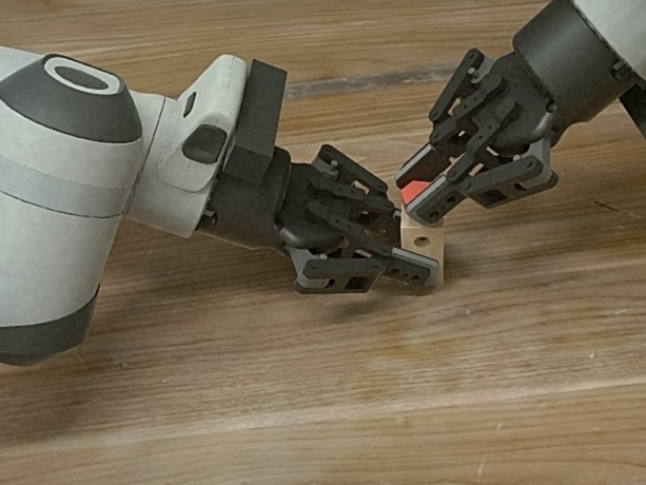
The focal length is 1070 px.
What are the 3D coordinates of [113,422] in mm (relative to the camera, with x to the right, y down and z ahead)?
(-141, 121, 726)

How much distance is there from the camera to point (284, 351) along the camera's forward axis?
75.8cm

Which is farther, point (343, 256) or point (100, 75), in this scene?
point (343, 256)

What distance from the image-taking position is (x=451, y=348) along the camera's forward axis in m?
0.75

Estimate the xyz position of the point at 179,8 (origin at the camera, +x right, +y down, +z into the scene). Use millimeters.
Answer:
(-142, -232, 1072)

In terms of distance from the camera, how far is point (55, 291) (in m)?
0.63

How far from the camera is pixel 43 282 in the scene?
624mm

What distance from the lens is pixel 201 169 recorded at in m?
0.70

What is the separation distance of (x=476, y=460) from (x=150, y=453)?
213mm

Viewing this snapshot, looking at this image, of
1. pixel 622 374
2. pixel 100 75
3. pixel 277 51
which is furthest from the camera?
pixel 277 51

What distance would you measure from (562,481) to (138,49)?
0.59 m

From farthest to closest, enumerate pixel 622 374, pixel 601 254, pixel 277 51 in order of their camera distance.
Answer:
pixel 277 51 → pixel 601 254 → pixel 622 374

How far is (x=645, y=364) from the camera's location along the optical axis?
0.73 meters

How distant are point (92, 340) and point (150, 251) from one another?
0.302ft

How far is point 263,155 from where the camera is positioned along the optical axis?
67.3 cm

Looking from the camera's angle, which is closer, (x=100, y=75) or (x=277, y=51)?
(x=100, y=75)

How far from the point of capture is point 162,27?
1.05 m

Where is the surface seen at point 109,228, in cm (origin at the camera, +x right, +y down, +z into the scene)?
(-12.7, -0.8, 64.3)

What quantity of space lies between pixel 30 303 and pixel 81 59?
17.81 inches

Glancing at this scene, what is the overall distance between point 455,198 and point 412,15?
1.223 ft

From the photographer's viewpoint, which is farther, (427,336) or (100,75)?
(427,336)

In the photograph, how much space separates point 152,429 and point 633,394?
0.32 m

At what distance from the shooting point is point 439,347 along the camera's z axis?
0.75 meters
